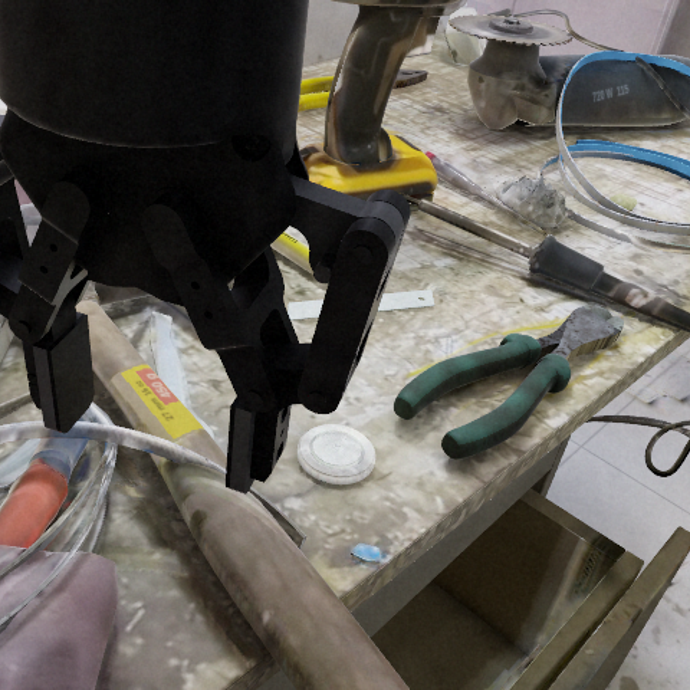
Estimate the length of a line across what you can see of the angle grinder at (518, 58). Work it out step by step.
Physical span ≈ 10.2 cm
Opposite edges: (515, 17), (524, 126)
Span in pixels = √((524 − 515)² + (126 − 17)²) = 109 px
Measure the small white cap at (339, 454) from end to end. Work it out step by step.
Physical span ≈ 3.9 cm
Opposite edges: (297, 454), (375, 454)
Span in pixels = 375 − 297 = 78 px
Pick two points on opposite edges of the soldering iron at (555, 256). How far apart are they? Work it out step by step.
Physical span ≈ 2.4 cm
Opposite edges: (548, 277), (561, 243)
Span in pixels = √((561 − 548)² + (277 − 243)²) = 36 px
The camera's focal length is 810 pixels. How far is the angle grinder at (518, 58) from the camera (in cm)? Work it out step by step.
Depth = focal length × physical span ÷ span in pixels = 810 × 10.2 ÷ 109 = 75.8 cm
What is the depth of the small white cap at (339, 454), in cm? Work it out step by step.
Depth = focal length × physical span ÷ span in pixels = 810 × 3.9 ÷ 78 = 40.5 cm
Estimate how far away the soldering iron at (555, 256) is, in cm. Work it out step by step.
Depth = focal length × physical span ÷ span in pixels = 810 × 2.4 ÷ 36 = 54.0 cm
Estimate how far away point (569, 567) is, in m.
0.674
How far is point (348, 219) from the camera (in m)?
0.197
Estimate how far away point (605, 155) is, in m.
0.749
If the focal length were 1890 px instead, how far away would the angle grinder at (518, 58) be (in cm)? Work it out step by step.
Depth = focal length × physical span ÷ span in pixels = 1890 × 10.2 ÷ 109 = 176.9 cm
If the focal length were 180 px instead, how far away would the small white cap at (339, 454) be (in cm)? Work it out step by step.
Depth = focal length × physical span ÷ span in pixels = 180 × 3.9 ÷ 78 = 9.0 cm
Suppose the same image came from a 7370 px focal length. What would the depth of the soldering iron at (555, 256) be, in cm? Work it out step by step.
Depth = focal length × physical span ÷ span in pixels = 7370 × 2.4 ÷ 36 = 491.3 cm
